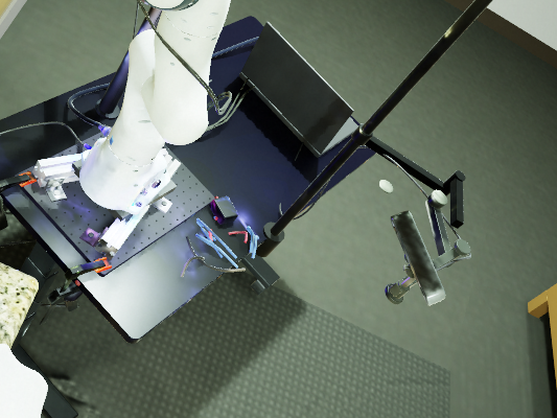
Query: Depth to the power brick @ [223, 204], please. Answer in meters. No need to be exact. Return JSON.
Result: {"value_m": 2.0}
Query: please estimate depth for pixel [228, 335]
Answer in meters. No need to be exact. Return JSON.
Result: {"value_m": 2.7}
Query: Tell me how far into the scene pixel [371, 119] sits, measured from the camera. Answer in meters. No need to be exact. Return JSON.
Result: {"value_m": 1.7}
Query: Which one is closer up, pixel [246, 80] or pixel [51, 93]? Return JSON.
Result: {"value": "pixel [246, 80]"}
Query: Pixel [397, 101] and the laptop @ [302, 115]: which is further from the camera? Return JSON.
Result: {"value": "laptop @ [302, 115]"}
